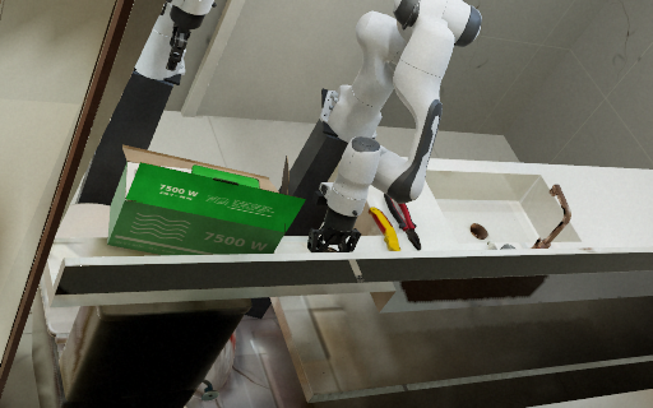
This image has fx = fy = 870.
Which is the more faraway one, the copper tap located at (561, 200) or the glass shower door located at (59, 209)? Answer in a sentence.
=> Looking at the copper tap located at (561, 200) and the glass shower door located at (59, 209), the one further back is the copper tap.
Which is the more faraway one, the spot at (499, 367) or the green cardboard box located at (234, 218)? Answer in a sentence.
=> Looking at the spot at (499, 367) and the green cardboard box located at (234, 218), the one further back is the spot at (499, 367).
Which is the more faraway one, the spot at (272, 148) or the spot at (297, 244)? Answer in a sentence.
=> Looking at the spot at (272, 148) and the spot at (297, 244), the one further back is the spot at (272, 148).
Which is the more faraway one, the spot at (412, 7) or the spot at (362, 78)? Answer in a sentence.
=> Looking at the spot at (412, 7) and the spot at (362, 78), the one further back is the spot at (362, 78).
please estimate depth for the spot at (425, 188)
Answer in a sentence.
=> In camera coordinates, the spot at (425, 188) has a depth of 2.60 m.
